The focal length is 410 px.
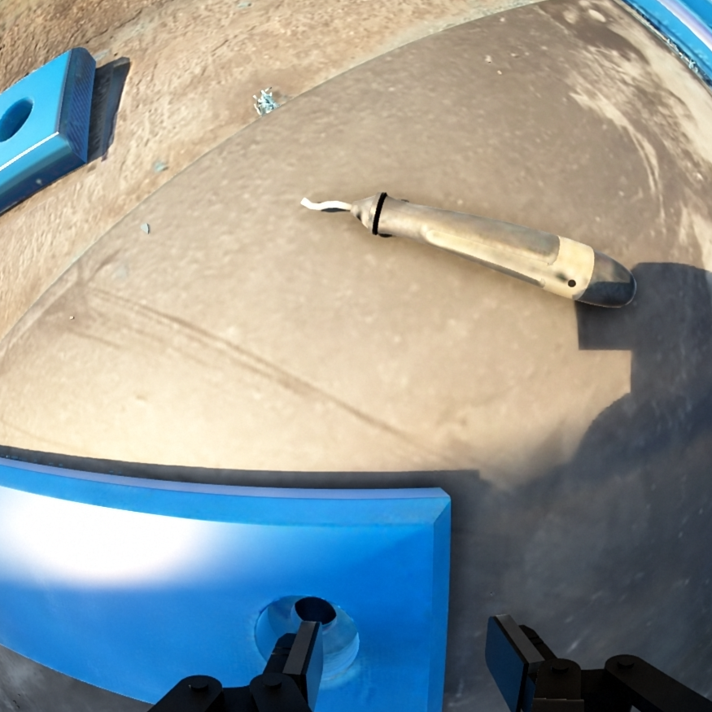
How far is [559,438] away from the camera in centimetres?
16.3

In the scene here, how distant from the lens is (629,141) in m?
0.187

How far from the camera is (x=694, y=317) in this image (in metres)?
0.169

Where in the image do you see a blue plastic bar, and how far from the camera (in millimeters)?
(10,131), 214 millimeters

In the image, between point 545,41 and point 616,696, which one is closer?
point 616,696

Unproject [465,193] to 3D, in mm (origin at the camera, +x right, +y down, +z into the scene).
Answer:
(52, -78, 182)

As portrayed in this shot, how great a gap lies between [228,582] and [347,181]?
17.8cm

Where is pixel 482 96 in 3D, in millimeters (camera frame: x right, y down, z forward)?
(69, -146, 192)

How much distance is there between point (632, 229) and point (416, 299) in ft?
0.421

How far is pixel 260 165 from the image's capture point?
7.40 inches

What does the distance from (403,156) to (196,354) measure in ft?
0.444

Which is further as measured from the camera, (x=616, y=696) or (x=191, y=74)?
(x=191, y=74)

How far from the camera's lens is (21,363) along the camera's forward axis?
17.6cm

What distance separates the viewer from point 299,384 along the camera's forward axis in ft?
0.558

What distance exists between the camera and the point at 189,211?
0.608ft

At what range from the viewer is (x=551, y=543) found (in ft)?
0.509

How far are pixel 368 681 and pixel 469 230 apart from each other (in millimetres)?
180

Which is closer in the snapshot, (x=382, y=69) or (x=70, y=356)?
(x=70, y=356)
